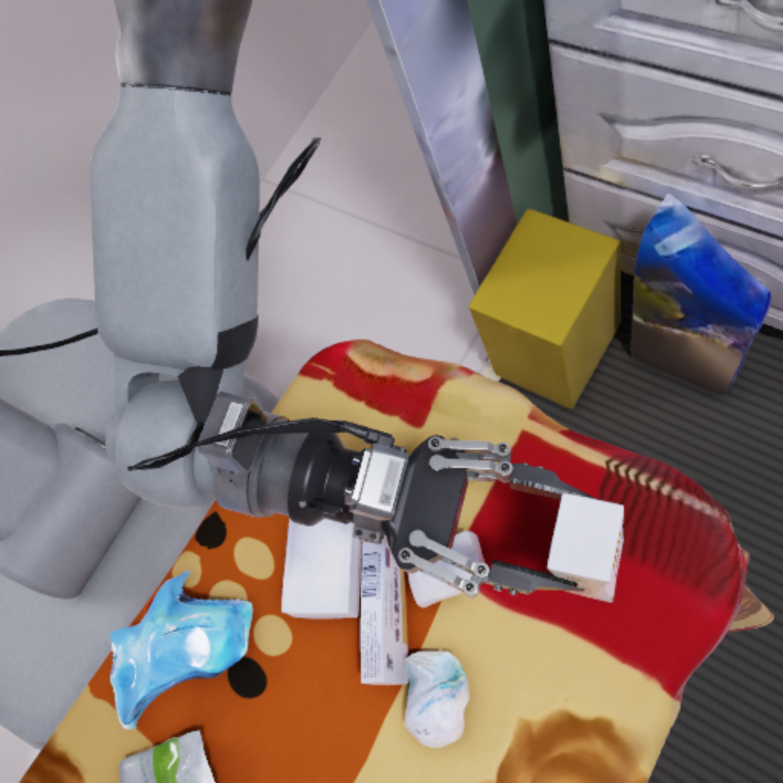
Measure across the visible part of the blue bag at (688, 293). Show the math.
True size ≈ 17.3 cm
Edge pixels: (634, 267), (760, 328)
Size in the image = √((760 - 634)² + (328 - 267)²) = 140 px
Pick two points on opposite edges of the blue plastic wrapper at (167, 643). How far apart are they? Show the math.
True size ≈ 12.3 cm
Edge pixels: (110, 680), (238, 599)
Size in the image = √((238 - 110)² + (680 - 599)²) = 151 px
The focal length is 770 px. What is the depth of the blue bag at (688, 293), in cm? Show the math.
Distance from the camera = focal length · true size / size in the image = 770 · 17.3 / 140 = 95.2 cm
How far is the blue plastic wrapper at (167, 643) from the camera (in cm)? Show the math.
Distance from the camera = focal length · true size / size in the image = 770 · 12.3 / 151 = 62.7 cm
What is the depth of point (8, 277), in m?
1.66
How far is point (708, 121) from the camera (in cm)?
81.8
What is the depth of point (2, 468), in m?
0.95
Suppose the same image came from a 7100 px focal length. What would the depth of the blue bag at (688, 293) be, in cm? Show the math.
Distance from the camera = focal length · true size / size in the image = 7100 · 17.3 / 140 = 877.4 cm
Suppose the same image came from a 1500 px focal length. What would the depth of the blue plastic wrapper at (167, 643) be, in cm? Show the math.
Distance from the camera = focal length · true size / size in the image = 1500 · 12.3 / 151 = 122.2 cm
